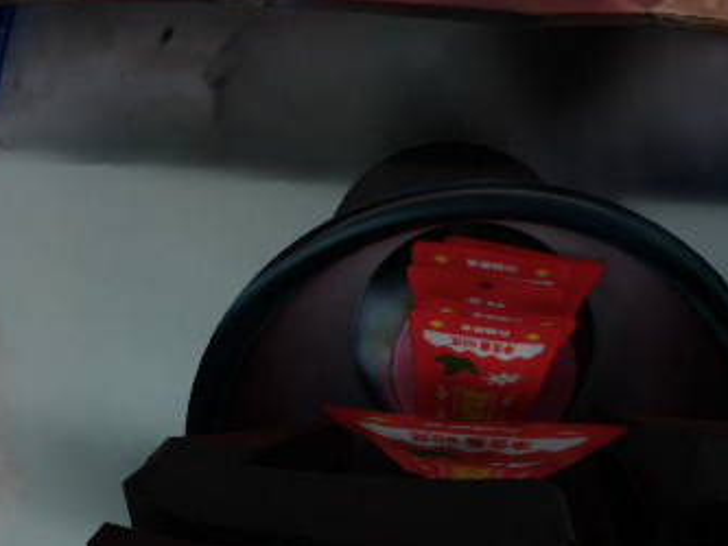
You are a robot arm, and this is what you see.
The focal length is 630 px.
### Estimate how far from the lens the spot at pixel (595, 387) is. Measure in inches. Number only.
18.2

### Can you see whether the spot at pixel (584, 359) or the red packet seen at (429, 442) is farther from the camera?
spot at pixel (584, 359)

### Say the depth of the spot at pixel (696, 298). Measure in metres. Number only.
0.220

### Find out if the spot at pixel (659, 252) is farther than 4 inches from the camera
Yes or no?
yes

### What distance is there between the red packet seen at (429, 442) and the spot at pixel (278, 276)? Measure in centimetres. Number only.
10.7

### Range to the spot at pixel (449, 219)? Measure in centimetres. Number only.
23.2

